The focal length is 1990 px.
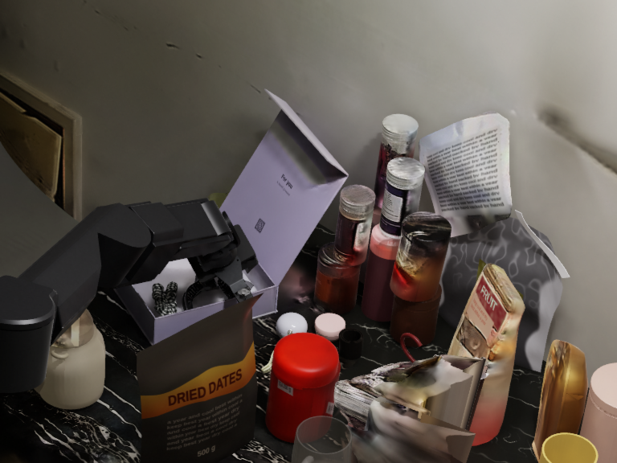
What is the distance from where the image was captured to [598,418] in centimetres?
304.8

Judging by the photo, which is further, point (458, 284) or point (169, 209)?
point (458, 284)

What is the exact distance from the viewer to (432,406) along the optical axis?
116.23 inches

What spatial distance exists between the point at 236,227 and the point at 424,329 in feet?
1.155

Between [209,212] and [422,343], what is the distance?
44.4cm

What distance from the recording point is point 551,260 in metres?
3.134

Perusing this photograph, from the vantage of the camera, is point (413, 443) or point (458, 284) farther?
point (458, 284)

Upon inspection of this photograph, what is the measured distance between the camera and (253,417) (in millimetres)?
3053

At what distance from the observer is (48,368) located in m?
3.059

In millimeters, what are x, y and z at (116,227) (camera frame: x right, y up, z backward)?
(-278, 6, -2873)

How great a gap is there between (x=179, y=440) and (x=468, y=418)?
1.480 ft

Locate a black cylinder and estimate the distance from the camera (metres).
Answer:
(353, 346), 3.233 metres

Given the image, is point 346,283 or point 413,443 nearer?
point 413,443

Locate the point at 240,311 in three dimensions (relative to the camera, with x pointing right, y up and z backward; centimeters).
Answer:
(-10.0, -11.8, -292.7)

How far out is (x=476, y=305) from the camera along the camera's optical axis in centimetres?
308.0

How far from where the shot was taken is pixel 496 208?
10.270 feet

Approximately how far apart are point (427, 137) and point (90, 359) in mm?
656

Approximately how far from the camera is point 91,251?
2784 mm
